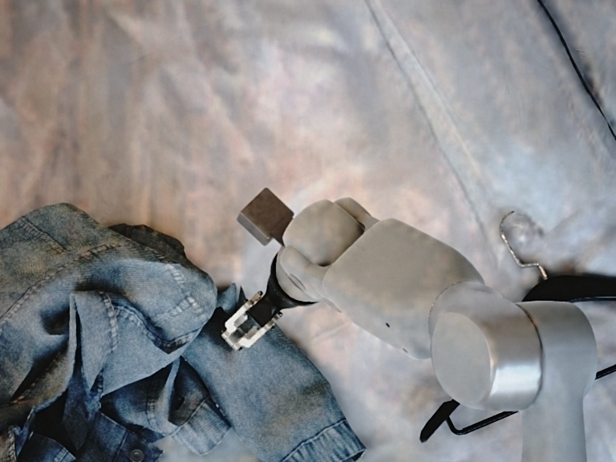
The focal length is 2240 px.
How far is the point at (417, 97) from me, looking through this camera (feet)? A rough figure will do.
The point at (417, 97) sits about 9 feet away.
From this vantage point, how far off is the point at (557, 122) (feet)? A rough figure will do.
I'd estimate 9 feet.
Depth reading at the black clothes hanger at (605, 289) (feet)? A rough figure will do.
Maybe 9 feet.
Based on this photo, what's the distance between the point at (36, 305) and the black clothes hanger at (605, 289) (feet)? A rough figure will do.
That's roughly 2 feet.
